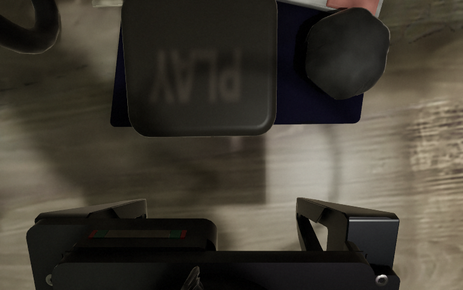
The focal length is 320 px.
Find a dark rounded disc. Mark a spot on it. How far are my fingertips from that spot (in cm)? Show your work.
Where the fingertips would meet: at (222, 210), depth ≈ 20.5 cm
Dark rounded disc: at (342, 61), depth ≈ 18.3 cm
Ahead = object depth - fingertip depth = 18.3 - 20.5 = -2.2 cm
Right of the fingertips ≈ 6.8 cm
Down from the fingertips ≈ -8.9 cm
Total distance = √(ahead² + right² + down²) = √((-2.2)² + 6.8² + (-8.9)²) = 11.4 cm
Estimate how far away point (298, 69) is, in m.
0.21
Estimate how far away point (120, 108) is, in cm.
21.2
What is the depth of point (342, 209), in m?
0.14
